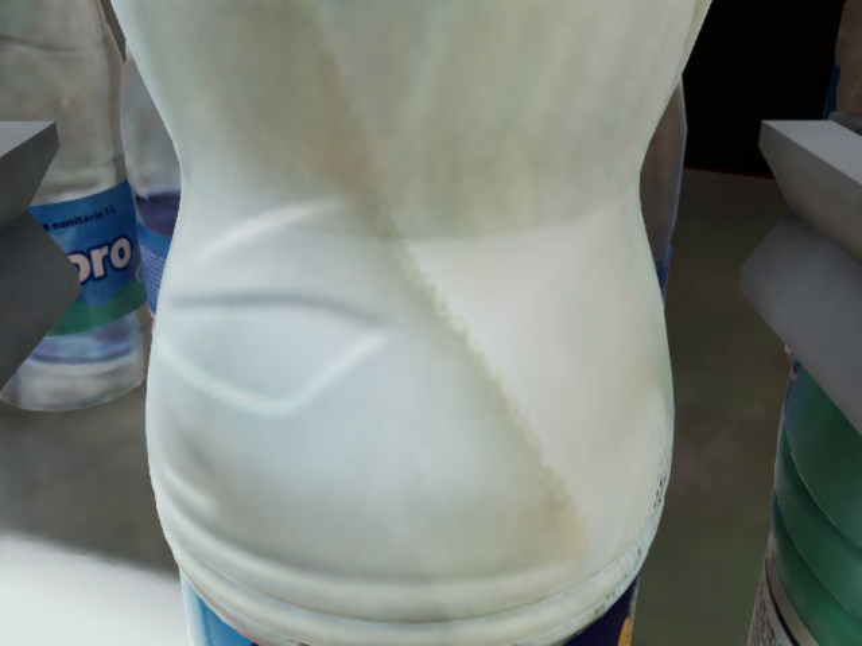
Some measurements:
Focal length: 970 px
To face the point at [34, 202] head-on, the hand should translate 12.6 centimetres left and 6.3 centimetres down.
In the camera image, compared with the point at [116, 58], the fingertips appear lower.
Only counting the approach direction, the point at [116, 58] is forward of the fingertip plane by 23.1 centimetres.
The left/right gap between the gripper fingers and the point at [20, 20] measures 12.1 centimetres left.
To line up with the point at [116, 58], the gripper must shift left.
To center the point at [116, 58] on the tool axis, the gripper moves 10.1 centimetres left and 2.0 centimetres down.
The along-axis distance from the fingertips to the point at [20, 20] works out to 20.3 centimetres.
